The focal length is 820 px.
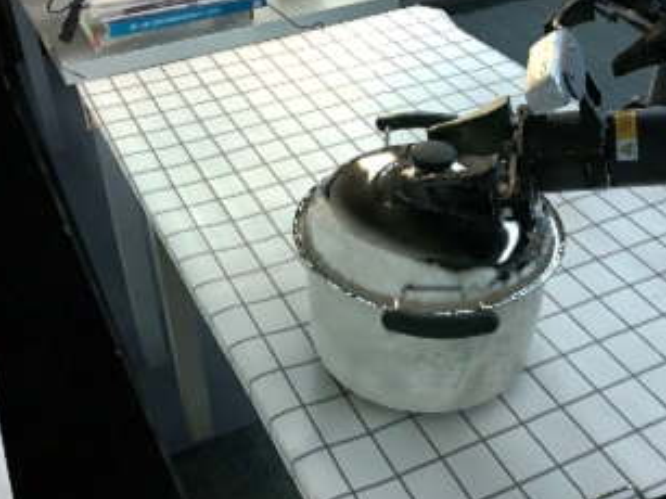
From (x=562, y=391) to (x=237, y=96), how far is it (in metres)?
0.648

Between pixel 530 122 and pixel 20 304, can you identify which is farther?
pixel 20 304

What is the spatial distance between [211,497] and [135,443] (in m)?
0.207

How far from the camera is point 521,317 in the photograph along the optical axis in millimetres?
653

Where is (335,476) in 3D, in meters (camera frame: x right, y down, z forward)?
(0.001, 0.176, 0.639)

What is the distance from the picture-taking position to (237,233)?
2.937ft

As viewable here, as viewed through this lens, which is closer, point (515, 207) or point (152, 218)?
point (515, 207)

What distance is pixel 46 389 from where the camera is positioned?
5.656 ft

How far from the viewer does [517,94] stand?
3.729 ft

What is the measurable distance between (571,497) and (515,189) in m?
0.239

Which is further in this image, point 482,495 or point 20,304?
point 20,304

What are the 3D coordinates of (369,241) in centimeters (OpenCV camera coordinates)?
(2.8, -0.6, 62.2)

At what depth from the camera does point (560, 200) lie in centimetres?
93.2

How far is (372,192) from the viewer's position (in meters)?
0.662

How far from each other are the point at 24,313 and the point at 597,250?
1461 millimetres

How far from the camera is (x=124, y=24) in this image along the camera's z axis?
1240mm

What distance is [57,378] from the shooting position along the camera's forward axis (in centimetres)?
174.8
